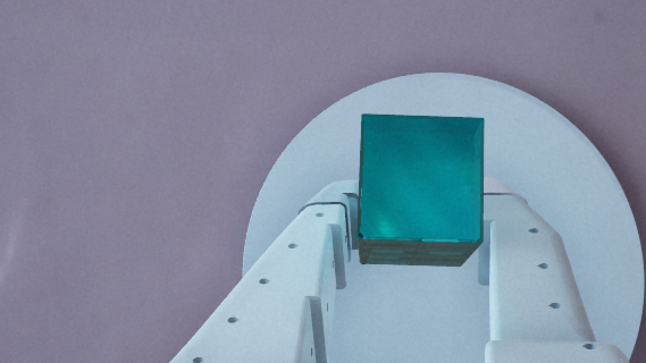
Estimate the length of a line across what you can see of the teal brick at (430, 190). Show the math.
Actual size ≈ 1.9 cm
Edge pixels: (358, 188), (483, 192)
Apparent size = √((483 − 358)² + (192 − 188)²) = 125 px
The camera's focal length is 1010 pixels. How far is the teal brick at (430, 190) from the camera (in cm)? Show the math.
Depth = focal length × actual size ÷ apparent size = 1010 × 1.9 ÷ 125 = 15.4 cm
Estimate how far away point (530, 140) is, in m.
0.23
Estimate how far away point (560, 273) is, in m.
0.16
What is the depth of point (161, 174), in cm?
22.3
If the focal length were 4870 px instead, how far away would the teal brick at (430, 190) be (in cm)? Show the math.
Depth = focal length × actual size ÷ apparent size = 4870 × 1.9 ÷ 125 = 74.0 cm
